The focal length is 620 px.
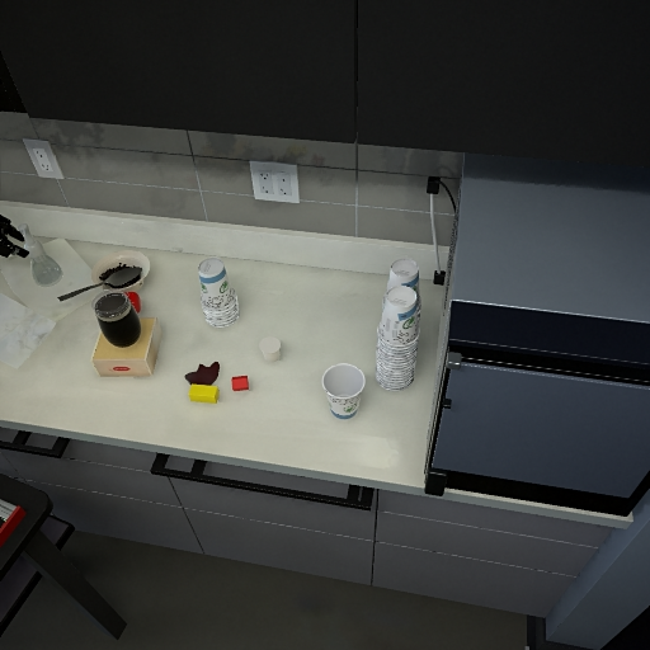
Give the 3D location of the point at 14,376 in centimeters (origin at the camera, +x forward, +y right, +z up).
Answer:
(147.5, -73.3, -12.1)

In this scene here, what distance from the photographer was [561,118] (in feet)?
2.950

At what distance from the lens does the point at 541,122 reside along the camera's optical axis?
909 millimetres

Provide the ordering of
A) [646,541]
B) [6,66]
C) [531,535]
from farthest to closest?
[531,535], [646,541], [6,66]

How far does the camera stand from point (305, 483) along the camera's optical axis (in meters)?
1.400

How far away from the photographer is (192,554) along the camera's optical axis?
6.570ft

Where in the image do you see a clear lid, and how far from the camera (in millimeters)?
[103,302], 1375 millimeters

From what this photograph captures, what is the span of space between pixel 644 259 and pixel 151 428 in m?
1.024

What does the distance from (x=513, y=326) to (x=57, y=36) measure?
82.5 cm

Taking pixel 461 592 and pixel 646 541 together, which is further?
pixel 461 592

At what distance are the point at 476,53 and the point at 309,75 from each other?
0.241 metres

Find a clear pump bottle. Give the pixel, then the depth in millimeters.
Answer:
(46, 269), 1630 millimeters

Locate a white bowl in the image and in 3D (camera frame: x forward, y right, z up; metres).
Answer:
[118,264], at (1.674, -0.553, 0.162)

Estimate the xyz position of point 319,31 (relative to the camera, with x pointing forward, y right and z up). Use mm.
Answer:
(872, -8, 410)

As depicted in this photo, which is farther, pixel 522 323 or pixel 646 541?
pixel 646 541

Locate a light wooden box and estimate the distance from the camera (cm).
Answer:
(130, 358), 141.8 cm

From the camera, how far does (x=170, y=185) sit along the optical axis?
5.233 feet

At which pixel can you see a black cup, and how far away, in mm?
[125,323], 1376 mm

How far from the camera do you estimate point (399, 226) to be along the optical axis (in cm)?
155.1

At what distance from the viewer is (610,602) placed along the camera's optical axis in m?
1.439

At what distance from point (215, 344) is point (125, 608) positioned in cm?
96.2

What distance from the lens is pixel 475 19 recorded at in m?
0.821
